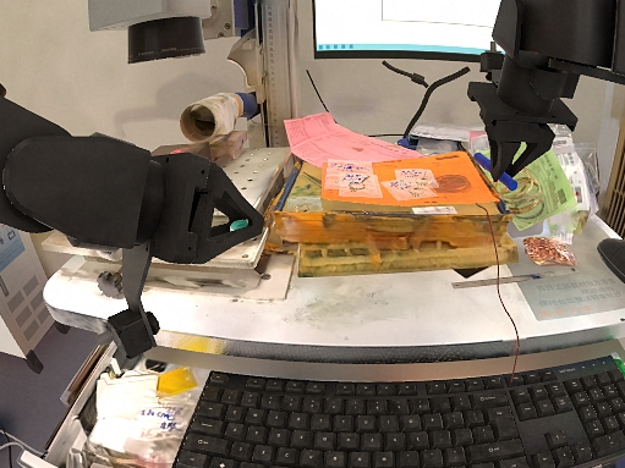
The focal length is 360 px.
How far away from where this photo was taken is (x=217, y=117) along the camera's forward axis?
0.41 meters

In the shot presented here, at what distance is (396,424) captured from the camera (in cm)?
27.6

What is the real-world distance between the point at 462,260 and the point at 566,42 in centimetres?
25.9

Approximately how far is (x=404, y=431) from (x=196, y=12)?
0.45m

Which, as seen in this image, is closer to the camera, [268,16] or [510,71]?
[510,71]

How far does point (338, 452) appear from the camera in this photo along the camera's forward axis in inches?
10.11

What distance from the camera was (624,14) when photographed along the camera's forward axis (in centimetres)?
13.6

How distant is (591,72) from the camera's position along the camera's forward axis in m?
0.18

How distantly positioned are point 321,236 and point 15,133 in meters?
0.31

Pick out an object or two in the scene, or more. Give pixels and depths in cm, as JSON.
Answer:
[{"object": "black keyboard", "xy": [401, 440], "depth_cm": 26.1}, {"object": "translucent mat", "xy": [597, 293], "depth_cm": 31.1}]

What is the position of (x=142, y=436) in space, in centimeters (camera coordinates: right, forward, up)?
(-16.2, 28.4, -19.6)

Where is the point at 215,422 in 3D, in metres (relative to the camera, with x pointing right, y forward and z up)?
(-0.086, 0.286, -0.168)

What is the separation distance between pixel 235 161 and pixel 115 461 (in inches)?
15.31

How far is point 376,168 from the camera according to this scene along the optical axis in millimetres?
501

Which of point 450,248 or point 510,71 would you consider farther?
point 450,248

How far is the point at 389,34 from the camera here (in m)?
0.52

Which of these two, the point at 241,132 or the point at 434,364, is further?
the point at 241,132

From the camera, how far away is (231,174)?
43.1cm
